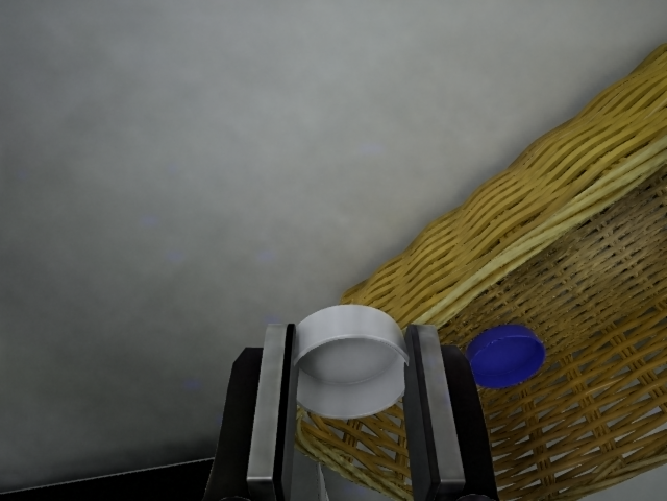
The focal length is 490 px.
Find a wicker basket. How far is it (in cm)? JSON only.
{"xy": [519, 215], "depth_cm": 15.6}
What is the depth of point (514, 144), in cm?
19.6
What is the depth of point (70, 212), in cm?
19.5
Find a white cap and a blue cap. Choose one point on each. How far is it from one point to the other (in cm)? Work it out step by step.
White cap: pixel (334, 382), depth ≈ 12.9 cm
Blue cap: pixel (489, 362), depth ≈ 26.2 cm
Difference across the image ≈ 8.7 cm
Depth difference = 26.2 − 12.9 = 13.3 cm
Total distance = √(difference across the image² + depth difference²) = √(8.7² + 13.3²) = 15.9 cm
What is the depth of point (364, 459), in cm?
21.2
